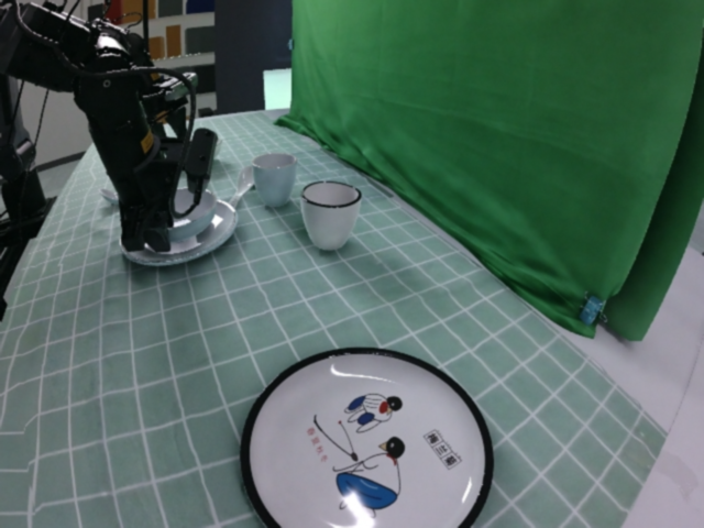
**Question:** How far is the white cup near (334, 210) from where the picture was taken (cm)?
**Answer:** 39.3 centimeters

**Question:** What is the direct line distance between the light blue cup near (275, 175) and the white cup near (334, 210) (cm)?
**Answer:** 15.0 centimeters

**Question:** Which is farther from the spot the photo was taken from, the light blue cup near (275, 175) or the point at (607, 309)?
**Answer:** the light blue cup near (275, 175)

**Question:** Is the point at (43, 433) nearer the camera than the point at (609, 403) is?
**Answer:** yes

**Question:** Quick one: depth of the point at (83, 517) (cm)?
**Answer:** 14.9 centimeters

